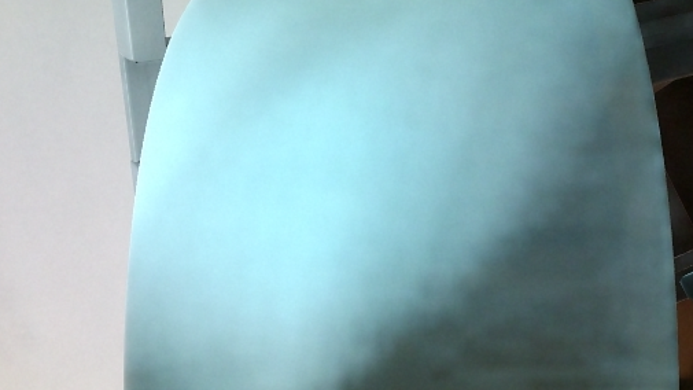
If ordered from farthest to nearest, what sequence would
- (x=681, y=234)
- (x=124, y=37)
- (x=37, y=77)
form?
(x=37, y=77)
(x=124, y=37)
(x=681, y=234)

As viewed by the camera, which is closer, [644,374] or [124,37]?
[644,374]

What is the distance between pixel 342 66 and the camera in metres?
0.078

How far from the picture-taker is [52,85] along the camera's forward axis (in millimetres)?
324

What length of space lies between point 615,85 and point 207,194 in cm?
3.7

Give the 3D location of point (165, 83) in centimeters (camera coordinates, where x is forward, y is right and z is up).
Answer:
(8.5, -1.9, 1.2)

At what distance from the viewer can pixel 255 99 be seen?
0.078 meters

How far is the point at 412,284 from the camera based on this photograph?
6.8 centimetres

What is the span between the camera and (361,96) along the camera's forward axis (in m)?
0.075

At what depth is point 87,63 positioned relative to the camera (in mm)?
328

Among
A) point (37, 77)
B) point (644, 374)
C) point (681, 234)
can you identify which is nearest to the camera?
point (644, 374)

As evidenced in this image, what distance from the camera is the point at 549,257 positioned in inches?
2.60

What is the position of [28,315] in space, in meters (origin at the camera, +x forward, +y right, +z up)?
(0.354, -0.137, -0.052)

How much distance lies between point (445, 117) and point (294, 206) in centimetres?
1.5

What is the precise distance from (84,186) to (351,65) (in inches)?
11.45

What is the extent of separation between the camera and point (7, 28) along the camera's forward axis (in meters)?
0.307

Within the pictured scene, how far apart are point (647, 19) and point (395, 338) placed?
0.098m

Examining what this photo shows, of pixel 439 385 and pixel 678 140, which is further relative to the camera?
pixel 678 140

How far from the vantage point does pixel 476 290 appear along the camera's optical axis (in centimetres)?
6.7

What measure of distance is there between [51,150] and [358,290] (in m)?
0.291

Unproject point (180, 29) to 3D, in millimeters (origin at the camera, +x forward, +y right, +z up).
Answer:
(91, -18, 18)

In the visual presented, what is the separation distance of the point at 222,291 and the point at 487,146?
0.086 feet

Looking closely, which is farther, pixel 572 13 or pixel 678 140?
pixel 678 140
